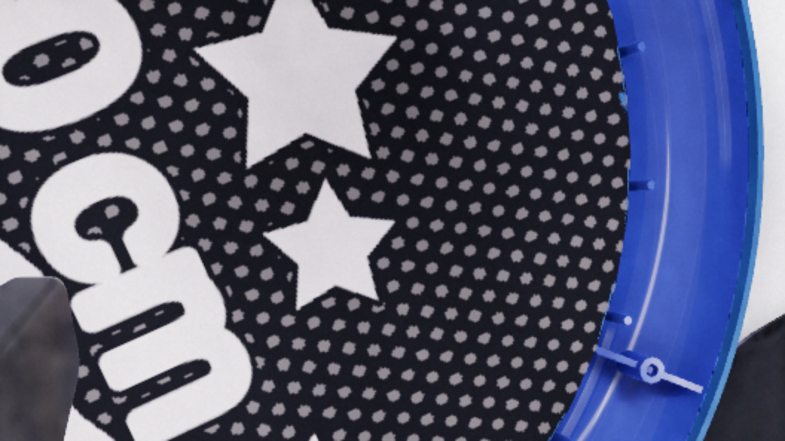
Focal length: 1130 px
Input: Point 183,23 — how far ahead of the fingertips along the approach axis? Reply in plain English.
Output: Counting only the direction the gripper points, point 183,23 is ahead of the jaw tips by 14.4 cm.
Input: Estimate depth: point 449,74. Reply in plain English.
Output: From the viewpoint of this photo, point 449,74 is 25.1 cm away.
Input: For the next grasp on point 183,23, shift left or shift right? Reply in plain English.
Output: To reach point 183,23, the hand has to go left.
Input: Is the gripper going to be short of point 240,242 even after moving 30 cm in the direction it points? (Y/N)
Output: N
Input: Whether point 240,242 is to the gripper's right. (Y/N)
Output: N
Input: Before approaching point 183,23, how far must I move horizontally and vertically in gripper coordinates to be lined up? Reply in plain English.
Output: The sideways and vertical offset from the gripper's axis to point 183,23 is 5.3 cm to the left and 2.0 cm down.
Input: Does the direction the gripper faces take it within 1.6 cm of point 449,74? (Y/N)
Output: N
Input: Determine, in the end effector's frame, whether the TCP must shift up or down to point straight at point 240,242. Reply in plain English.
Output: For pointing at point 240,242, the required vertical shift in the gripper's own frame is down.
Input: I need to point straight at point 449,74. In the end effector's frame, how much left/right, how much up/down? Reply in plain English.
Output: The sideways and vertical offset from the gripper's axis to point 449,74 is 0.4 cm to the right and 3.5 cm down.
